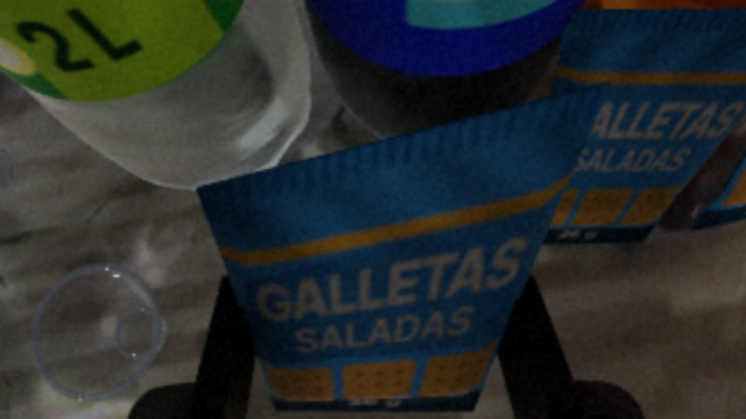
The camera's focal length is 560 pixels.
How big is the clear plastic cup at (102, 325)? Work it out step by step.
True span ≈ 5.3 cm
Endpoints: (46, 382), (146, 282)
Span in the image = sqrt((146 - 46)^2 + (382 - 282)^2) = 141 px
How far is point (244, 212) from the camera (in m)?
0.101
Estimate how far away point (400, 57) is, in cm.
16.1
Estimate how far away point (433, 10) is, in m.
0.136
